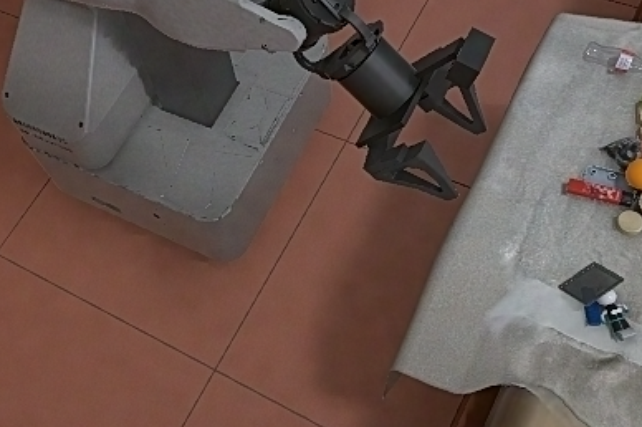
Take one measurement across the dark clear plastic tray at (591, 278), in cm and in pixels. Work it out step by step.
Real span ≈ 6.3 cm
Edge pixels: (570, 297), (610, 270)
Span in the image = √((610 − 570)² + (297 − 270)²) = 48 px
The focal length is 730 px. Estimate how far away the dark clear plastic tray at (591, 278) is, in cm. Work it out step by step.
Depth = focal length × real span / span in the image = 730 × 6.3 / 48 = 95.8 cm
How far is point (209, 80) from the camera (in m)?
1.37
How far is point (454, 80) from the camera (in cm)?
61.7
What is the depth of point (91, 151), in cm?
140.4
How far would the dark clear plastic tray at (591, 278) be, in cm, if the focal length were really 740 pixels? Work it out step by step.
Depth = focal length × real span / span in the image = 740 × 6.3 / 48 = 97.1 cm
